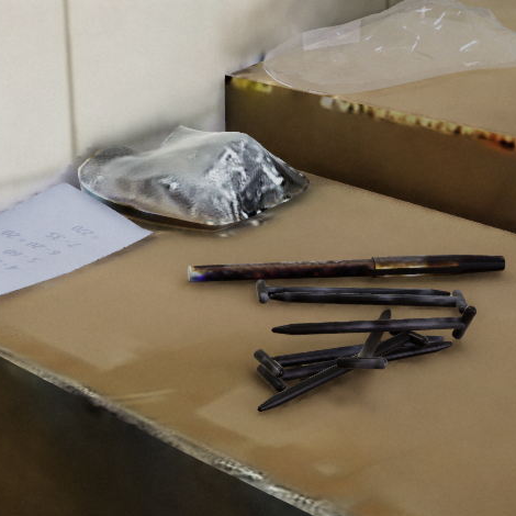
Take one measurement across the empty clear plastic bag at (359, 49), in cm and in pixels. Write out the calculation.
Actual size ≈ 15.3 cm
Opposite edges: (262, 64), (504, 27)
Size in pixels = √((504 − 262)² + (64 − 27)²) = 245 px
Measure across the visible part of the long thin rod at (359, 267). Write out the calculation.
Actual size ≈ 15.3 cm
Opposite edges: (187, 275), (504, 262)
Size in pixels = √((504 − 187)² + (275 − 262)²) = 317 px
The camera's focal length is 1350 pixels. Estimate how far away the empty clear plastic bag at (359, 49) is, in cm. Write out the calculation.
Distance from the camera = focal length × actual size / size in pixels = 1350 × 15.3 / 245 = 84.3 cm
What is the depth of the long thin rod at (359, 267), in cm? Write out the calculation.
Distance from the camera = focal length × actual size / size in pixels = 1350 × 15.3 / 317 = 65.2 cm
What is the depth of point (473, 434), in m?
0.514
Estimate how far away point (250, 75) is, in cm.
81.3
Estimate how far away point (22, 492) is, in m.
0.590
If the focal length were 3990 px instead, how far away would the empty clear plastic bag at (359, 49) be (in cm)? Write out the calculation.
Distance from the camera = focal length × actual size / size in pixels = 3990 × 15.3 / 245 = 249.2 cm
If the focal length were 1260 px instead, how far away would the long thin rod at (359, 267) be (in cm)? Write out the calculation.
Distance from the camera = focal length × actual size / size in pixels = 1260 × 15.3 / 317 = 60.8 cm
